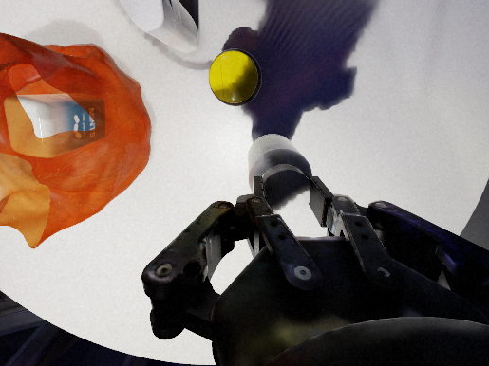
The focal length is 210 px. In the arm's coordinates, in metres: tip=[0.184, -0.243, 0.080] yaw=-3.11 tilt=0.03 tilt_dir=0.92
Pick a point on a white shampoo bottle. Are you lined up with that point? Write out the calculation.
White shampoo bottle: at (178, 39)
Going straight down, the gripper lands at: (276, 166)
Offset right in the image ≈ -0.092 m
Offset up in the image ≈ 0.116 m
Image right, in the arm's axes = (cos(yaw), sin(yaw)) = (cos(-3.11), sin(-3.11)) = (-1.000, -0.032)
Image up, in the arm's axes = (-sin(yaw), cos(yaw)) = (0.032, -1.000)
Move = offset right × image right + offset up × image up = -0.092 × (-1.000, -0.032) + 0.116 × (0.032, -1.000) = (0.096, -0.113) m
Target = tip + move = (0.184, -0.243) + (0.096, -0.113) = (0.280, -0.356) m
Distance to move = √(0.096² + (-0.113)²) = 0.148 m
Lined up (within 0.02 m)? 0.148 ≥ 0.02, so no
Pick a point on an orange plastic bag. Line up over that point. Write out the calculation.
Orange plastic bag: at (75, 175)
Going straight down, the gripper lands at: (276, 166)
Offset right in the image ≈ -0.202 m
Offset up in the image ≈ -0.010 m
Image right, in the arm's axes = (cos(yaw), sin(yaw)) = (cos(-3.11), sin(-3.11)) = (-1.000, -0.032)
Image up, in the arm's axes = (-sin(yaw), cos(yaw)) = (0.032, -1.000)
Move = offset right × image right + offset up × image up = -0.202 × (-1.000, -0.032) + (-0.010) × (0.032, -1.000) = (0.202, 0.016) m
Target = tip + move = (0.184, -0.243) + (0.202, 0.016) = (0.386, -0.227) m
Distance to move = √(0.202² + 0.016²) = 0.203 m
Lined up before the move (within 0.02 m)? 0.203 ≥ 0.02, so no
